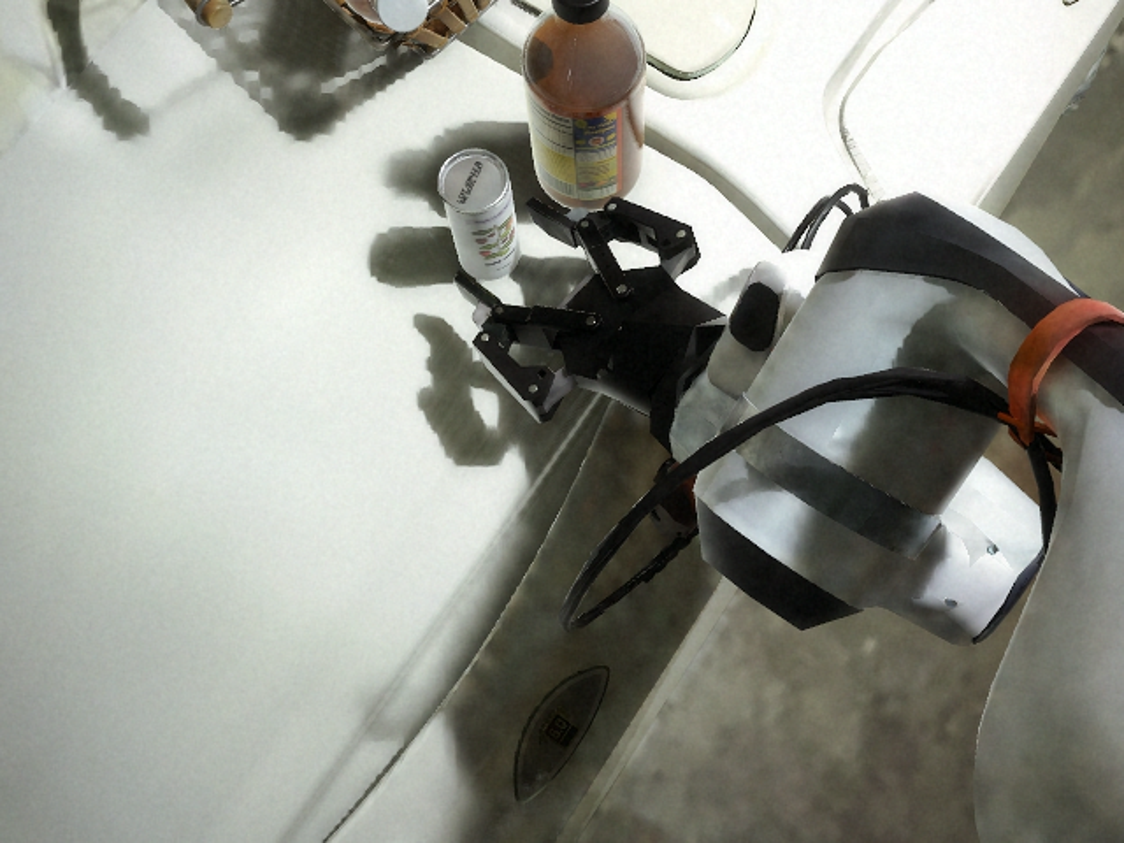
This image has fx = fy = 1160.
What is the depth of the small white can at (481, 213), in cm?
68.5
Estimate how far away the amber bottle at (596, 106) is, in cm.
66.8
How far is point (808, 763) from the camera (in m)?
1.511
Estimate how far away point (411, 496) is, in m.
0.701
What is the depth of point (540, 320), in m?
0.650
